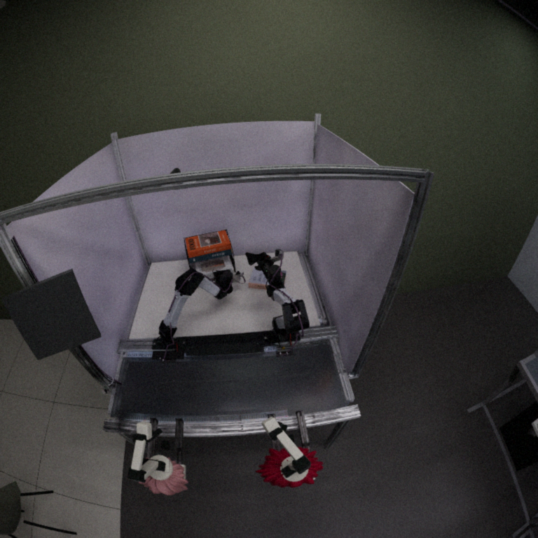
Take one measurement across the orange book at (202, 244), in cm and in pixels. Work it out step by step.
True span ≈ 27.1 cm
Edges: (187, 248), (228, 239)
Apparent span = √((228 − 187)² + (248 − 239)²) = 42 px
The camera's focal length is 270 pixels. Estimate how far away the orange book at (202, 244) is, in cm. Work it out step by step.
Distance from the camera = focal length × true span / apparent span = 270 × 27.1 / 42 = 174.2 cm
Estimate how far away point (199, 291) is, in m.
1.714
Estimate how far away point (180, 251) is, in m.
1.975
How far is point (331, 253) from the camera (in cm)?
147.9
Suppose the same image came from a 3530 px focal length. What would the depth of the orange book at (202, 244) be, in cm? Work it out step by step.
Distance from the camera = focal length × true span / apparent span = 3530 × 27.1 / 42 = 2277.7 cm
